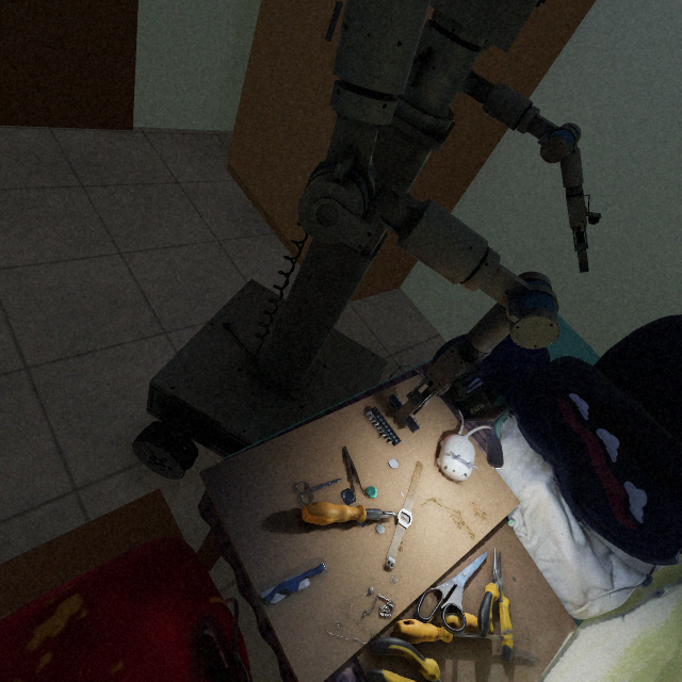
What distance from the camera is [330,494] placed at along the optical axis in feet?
2.449

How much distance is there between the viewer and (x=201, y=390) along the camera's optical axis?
1.221 meters

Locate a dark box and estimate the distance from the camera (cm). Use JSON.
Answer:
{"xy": [485, 395], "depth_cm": 94.3}

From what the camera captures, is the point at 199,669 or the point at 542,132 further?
the point at 542,132

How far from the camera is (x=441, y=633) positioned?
0.665 metres

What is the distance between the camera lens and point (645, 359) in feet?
3.519

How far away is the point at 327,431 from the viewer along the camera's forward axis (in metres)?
0.823

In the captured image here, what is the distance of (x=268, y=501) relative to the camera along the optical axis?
0.698 metres

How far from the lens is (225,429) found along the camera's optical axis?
1.197 meters

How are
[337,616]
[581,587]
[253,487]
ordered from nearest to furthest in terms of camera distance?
[337,616] → [253,487] → [581,587]

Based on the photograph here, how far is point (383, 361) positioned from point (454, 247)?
104.7cm

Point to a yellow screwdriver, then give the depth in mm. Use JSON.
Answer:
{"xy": [319, 510], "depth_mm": 685}

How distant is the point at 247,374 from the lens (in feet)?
4.305

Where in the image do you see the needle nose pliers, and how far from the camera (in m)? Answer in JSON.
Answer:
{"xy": [492, 588], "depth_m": 0.747}

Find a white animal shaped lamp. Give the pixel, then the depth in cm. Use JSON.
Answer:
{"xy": [450, 461], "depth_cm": 84.3}

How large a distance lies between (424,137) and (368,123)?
34.4 cm

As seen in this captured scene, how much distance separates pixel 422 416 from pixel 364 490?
23.6 cm

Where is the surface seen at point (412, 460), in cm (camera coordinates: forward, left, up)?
(85.7, -14.2, -23.7)

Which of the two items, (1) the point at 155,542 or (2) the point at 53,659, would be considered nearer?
(2) the point at 53,659

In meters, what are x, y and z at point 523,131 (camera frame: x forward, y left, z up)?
(1.055, -0.445, 0.510)

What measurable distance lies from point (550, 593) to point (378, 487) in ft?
1.270
